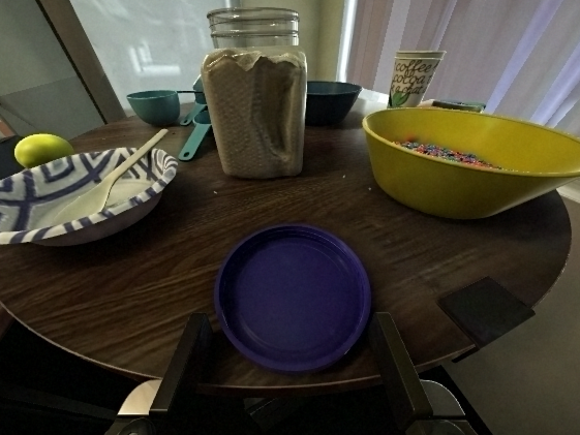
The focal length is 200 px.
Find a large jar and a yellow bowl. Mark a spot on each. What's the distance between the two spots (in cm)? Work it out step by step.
Large jar: at (243, 53), depth ≈ 16.8 cm
Yellow bowl: at (448, 188), depth ≈ 15.1 cm
Difference in the image plane ≈ 19.7 cm
Depth difference = 16.8 − 15.1 = 1.7 cm
Total distance = √(difference in the image plane² + depth difference²) = √(19.7² + 1.7²) = 19.8 cm
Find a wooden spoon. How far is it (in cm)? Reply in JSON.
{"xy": [91, 207], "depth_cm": 19.1}
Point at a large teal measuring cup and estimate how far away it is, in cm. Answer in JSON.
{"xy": [154, 105], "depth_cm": 38.0}
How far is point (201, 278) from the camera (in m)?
0.140
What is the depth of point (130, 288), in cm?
13.5
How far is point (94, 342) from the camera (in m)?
0.110
